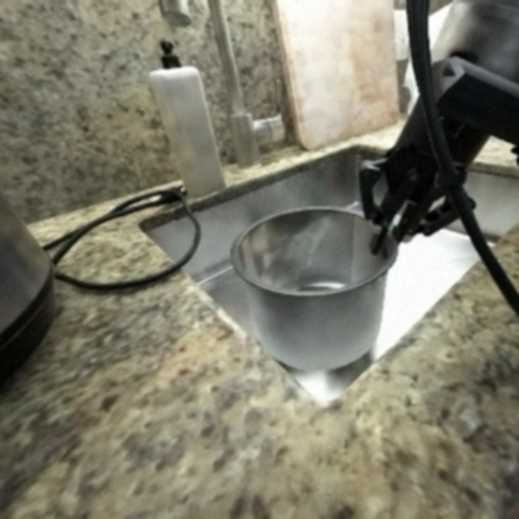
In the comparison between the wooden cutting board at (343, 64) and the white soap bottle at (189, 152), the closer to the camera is the white soap bottle.
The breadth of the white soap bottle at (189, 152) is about 6.5 centimeters.
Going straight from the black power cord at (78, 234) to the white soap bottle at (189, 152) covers 19.3 centimeters.
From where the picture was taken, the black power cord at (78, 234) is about 33.2 centimeters away.
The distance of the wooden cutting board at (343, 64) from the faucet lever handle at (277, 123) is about 24.4 centimeters.
